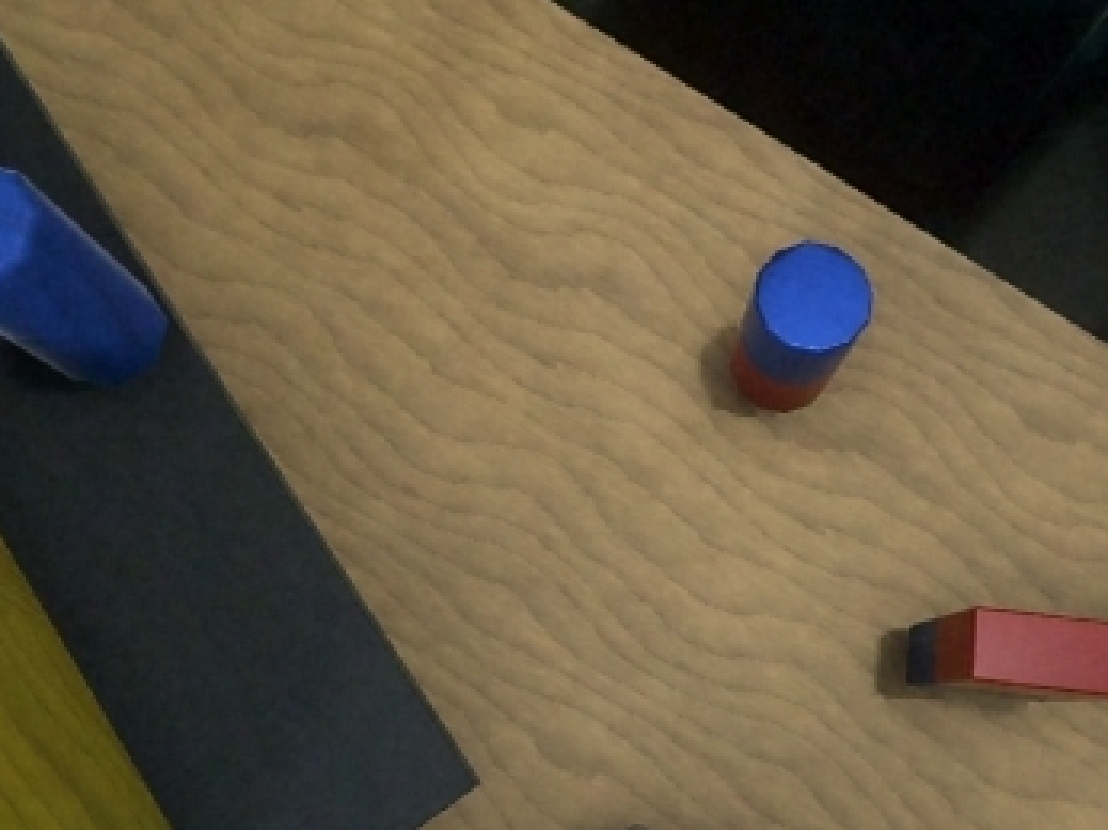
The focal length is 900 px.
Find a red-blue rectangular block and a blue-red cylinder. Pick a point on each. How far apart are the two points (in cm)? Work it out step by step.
Red-blue rectangular block: at (955, 639), depth ≈ 14.9 cm
Blue-red cylinder: at (827, 315), depth ≈ 15.2 cm
Offset in the image plane ≈ 5.8 cm
Depth offset = 15.2 - 14.9 = 0.3 cm
Distance = √(offset in the image plane² + depth offset²) = √(5.8² + 0.3²) = 5.8 cm
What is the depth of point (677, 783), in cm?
16.9
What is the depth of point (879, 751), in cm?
17.0
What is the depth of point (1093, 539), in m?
0.18
